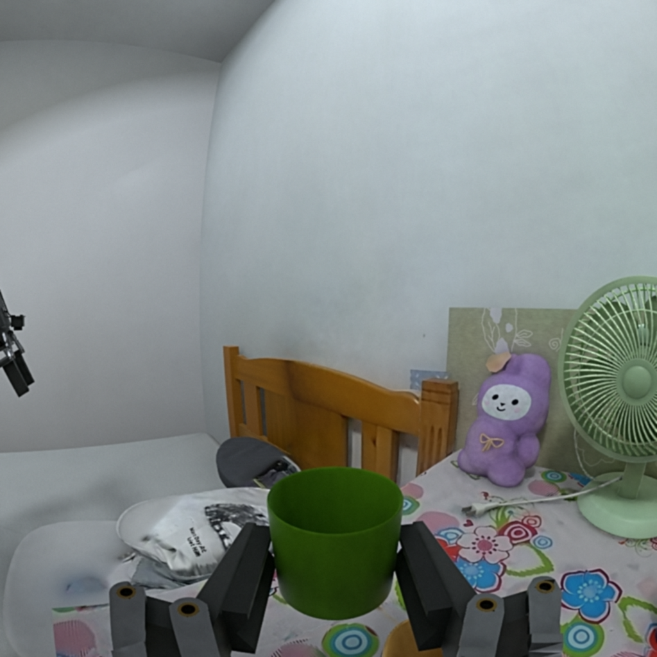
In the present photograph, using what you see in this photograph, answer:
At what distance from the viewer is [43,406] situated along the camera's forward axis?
1.257m

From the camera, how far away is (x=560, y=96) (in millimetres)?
407

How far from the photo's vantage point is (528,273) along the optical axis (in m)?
0.517

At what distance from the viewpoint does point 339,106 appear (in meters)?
0.874

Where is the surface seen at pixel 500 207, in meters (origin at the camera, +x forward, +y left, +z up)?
(0.546, -0.331, 0.232)

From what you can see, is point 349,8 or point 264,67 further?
point 264,67

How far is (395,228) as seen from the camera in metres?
0.752

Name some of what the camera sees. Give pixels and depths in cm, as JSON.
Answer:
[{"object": "light green desk fan", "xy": [634, 362], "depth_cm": 23.8}, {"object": "small green cup", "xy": [336, 579], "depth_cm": 9.0}, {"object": "purple plush rabbit", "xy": [494, 441], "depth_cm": 47.2}]

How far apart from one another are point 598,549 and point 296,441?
2.965 feet

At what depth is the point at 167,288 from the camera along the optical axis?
1.697 m

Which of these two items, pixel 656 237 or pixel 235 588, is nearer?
pixel 235 588

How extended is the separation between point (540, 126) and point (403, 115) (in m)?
0.360

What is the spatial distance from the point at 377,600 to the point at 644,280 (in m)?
0.386

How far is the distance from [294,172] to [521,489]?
3.648 ft

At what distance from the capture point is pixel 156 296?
166.0cm

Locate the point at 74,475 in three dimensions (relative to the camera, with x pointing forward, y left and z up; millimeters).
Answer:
(739, 790, -457)

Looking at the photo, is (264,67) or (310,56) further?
(264,67)

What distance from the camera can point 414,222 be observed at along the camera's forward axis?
70.7cm
